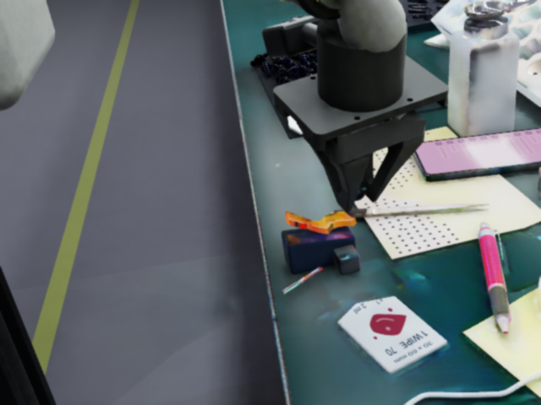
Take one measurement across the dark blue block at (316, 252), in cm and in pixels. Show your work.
Physical size ≈ 6.0 cm
Endpoints: (284, 253), (357, 252)
Apparent size = sqrt((357 - 284)^2 + (253 - 252)^2) = 73 px
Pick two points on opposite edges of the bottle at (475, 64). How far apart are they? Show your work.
Physical size ≈ 7.0 cm
Endpoints: (449, 59), (517, 72)
Apparent size = sqrt((517 - 449)^2 + (72 - 59)^2) = 69 px
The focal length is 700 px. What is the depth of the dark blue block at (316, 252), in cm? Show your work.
Depth = focal length * physical size / apparent size = 700 * 6.0 / 73 = 57.5 cm
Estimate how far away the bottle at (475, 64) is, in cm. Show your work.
Depth = focal length * physical size / apparent size = 700 * 7.0 / 69 = 71.0 cm
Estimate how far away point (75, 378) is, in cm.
160.3
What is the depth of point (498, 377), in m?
0.458
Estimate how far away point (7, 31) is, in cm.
49.7
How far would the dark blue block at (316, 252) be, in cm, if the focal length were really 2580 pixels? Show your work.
Depth = focal length * physical size / apparent size = 2580 * 6.0 / 73 = 212.1 cm
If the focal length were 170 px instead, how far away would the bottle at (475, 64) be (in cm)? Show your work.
Depth = focal length * physical size / apparent size = 170 * 7.0 / 69 = 17.2 cm
